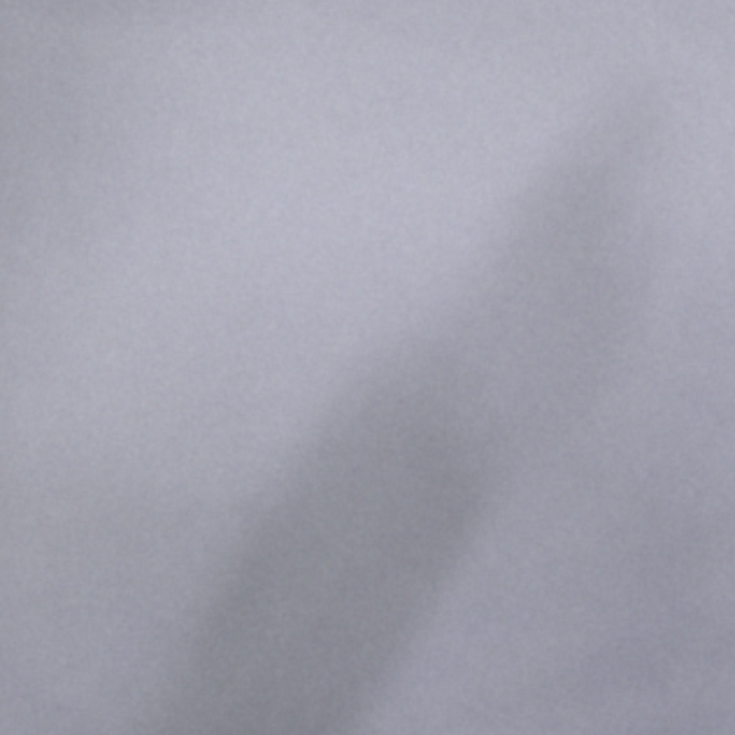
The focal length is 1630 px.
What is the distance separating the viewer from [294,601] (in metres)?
0.14

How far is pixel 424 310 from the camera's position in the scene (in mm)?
143

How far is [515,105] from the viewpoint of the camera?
14.3 cm

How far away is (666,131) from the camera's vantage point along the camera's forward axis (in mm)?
144

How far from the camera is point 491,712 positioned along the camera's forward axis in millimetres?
147

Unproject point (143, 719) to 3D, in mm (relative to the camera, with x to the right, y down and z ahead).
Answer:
(-19, 30, 141)

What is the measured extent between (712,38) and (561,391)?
0.112 ft

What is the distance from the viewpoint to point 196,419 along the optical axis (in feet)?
0.46

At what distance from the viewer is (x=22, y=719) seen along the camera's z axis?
0.14 meters

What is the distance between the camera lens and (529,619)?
0.483 ft

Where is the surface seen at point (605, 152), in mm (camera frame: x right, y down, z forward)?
(21, -19, 144)

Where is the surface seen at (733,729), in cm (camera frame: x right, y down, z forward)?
(3.4, 3.4, 15.4)

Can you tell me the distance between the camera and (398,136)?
142mm
